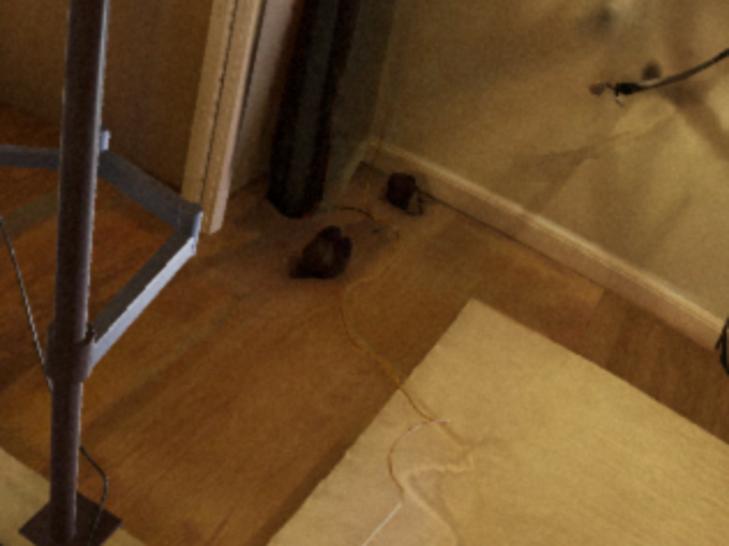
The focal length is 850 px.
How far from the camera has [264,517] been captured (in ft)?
6.705

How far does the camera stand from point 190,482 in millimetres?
2061

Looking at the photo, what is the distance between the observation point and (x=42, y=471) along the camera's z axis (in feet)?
6.381

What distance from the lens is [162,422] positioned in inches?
86.38

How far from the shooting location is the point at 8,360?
220.3 cm

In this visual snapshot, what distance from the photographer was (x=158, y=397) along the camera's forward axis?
2.263 meters

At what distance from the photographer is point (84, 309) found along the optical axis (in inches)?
26.09
